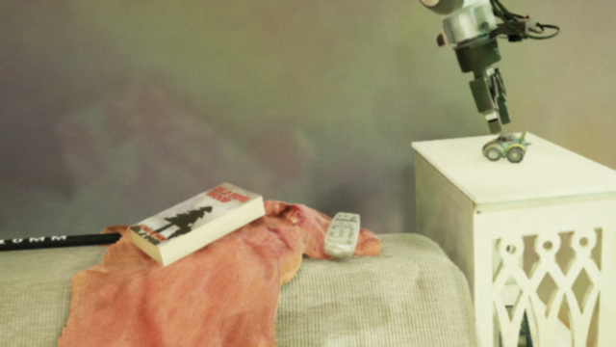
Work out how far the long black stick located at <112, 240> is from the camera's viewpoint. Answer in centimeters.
97.8 cm or so.
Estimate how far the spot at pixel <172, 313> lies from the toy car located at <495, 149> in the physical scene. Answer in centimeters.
Close to 64.2 cm.
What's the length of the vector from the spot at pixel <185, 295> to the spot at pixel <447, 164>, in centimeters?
Around 55.4 cm.
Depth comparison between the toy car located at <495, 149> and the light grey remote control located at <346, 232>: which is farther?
Farther: the toy car
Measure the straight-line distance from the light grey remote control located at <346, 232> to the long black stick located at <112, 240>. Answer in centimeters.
My estimate is 39.1 cm.
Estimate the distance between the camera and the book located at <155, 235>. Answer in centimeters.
Roughly 82.6 cm.
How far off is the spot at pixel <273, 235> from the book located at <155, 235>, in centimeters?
It comes to 16.5 cm.
